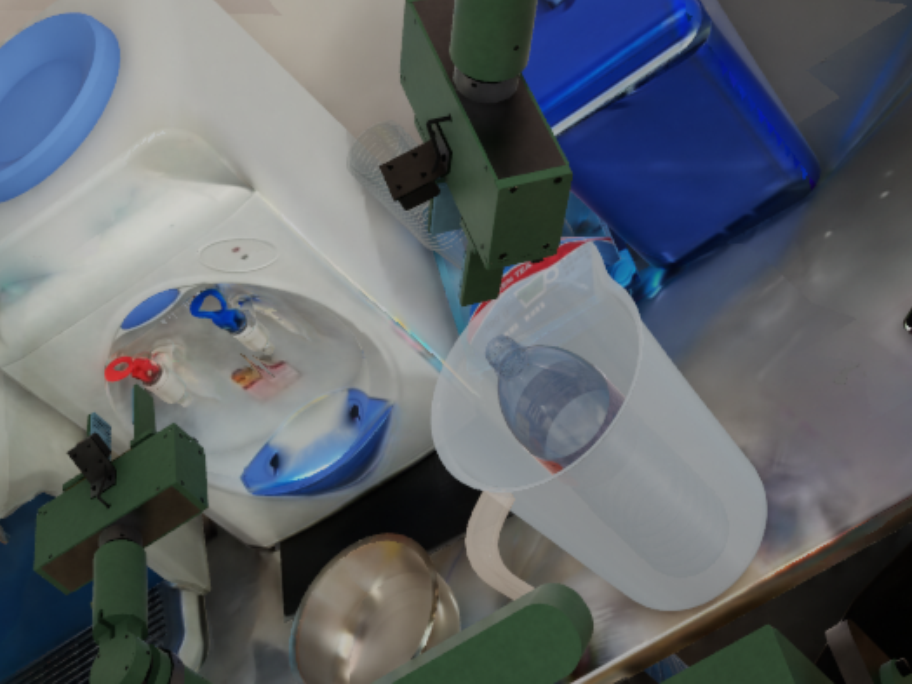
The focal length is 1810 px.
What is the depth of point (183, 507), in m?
1.499
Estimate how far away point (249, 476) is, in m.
1.816
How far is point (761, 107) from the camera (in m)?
1.676
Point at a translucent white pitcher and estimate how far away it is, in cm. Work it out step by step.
Position in the image: (676, 545)
Endpoints: (471, 320), (680, 610)
Apparent size = √((680 - 471)² + (610 - 320)²) = 357 px
True size ≈ 30.6 cm
Depth = focal length × true size / apparent size = 1810 × 30.6 / 357 = 155.1 cm
